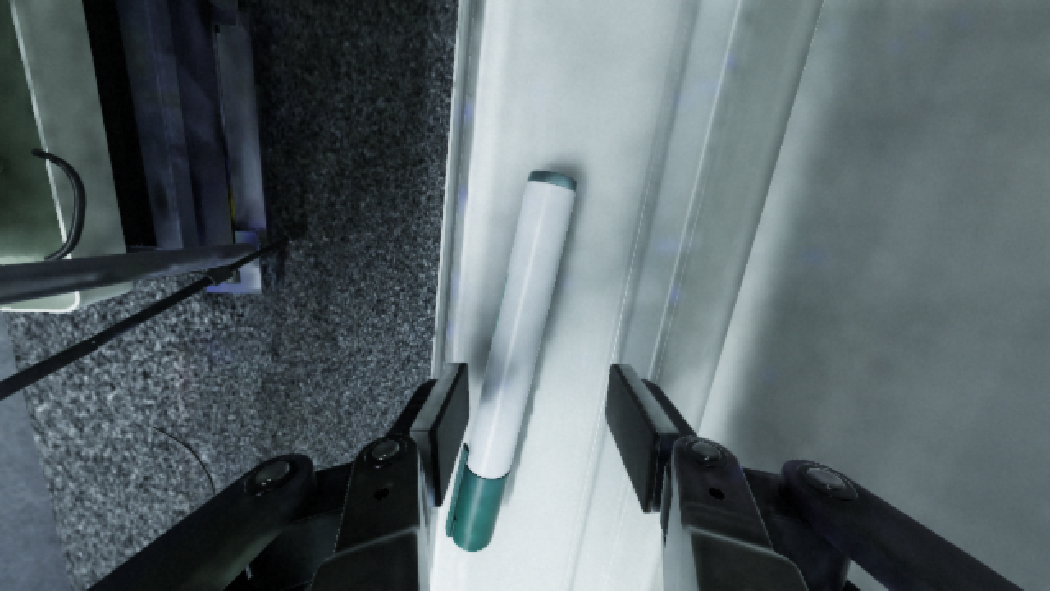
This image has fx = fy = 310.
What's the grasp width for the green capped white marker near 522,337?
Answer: 1.6cm
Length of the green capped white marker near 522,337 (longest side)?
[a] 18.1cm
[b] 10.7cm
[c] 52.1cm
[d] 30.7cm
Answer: [b] 10.7cm
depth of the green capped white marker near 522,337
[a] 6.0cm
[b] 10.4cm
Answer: [b] 10.4cm
